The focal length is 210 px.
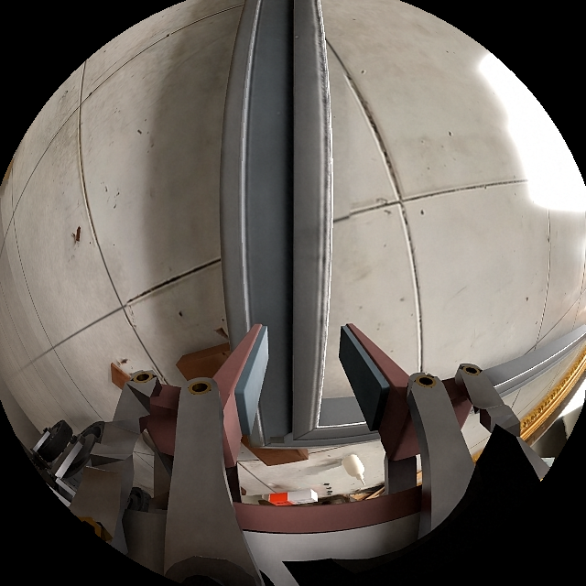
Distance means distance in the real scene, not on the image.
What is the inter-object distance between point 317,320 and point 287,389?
0.072 m

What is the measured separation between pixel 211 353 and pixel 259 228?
0.417ft

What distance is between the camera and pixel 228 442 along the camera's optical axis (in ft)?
0.146

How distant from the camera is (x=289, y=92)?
99 mm

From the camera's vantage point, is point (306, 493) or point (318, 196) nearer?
point (318, 196)

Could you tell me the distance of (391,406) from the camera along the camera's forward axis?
52 mm

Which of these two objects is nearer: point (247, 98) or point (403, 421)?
point (403, 421)

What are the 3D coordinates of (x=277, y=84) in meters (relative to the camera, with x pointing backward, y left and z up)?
(-0.097, 0.010, 0.141)

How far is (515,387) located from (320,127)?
0.445 meters

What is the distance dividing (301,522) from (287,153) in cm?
15.3

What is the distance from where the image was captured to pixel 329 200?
11.2 centimetres

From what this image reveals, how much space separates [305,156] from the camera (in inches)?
4.09

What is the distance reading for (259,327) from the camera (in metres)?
0.108

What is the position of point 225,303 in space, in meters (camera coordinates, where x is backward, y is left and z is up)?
(-0.150, 0.049, -0.008)

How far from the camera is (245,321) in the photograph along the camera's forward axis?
146 mm

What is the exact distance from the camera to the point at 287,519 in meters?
0.019

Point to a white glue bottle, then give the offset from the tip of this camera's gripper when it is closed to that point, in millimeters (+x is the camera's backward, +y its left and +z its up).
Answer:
(356, 470), offset (-127, -92, -247)

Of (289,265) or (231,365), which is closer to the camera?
(231,365)
